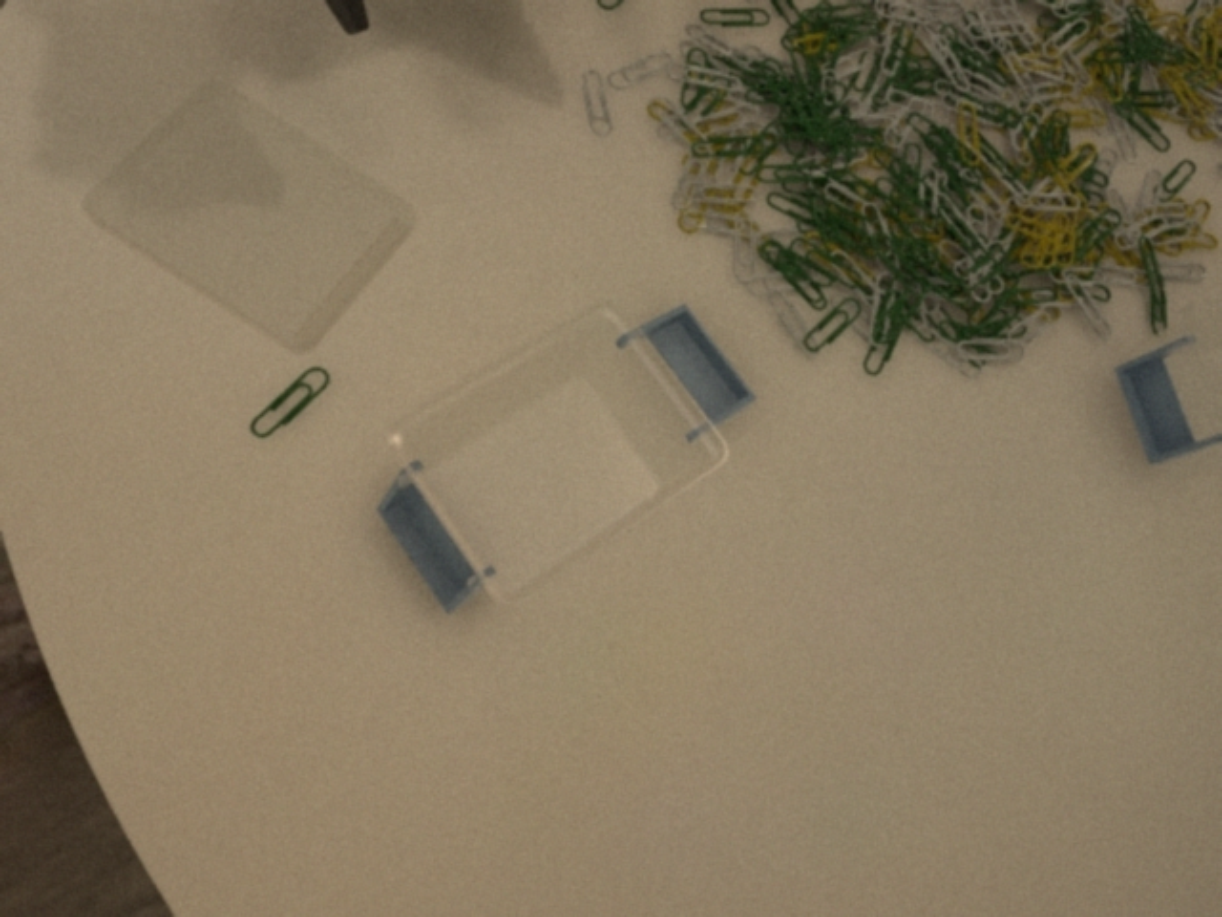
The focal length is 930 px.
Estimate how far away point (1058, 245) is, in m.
0.355
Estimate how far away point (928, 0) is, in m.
0.389
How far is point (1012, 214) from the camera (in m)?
0.355
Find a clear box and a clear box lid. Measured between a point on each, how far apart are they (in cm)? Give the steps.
Clear box: at (583, 474), depth ≈ 29.6 cm
Clear box lid: at (207, 188), depth ≈ 29.9 cm
Difference in the image plane ≈ 15.1 cm
Depth difference = 29.9 - 29.6 = 0.3 cm
Distance = √(difference in the image plane² + depth difference²) = √(15.1² + 0.3²) = 15.1 cm
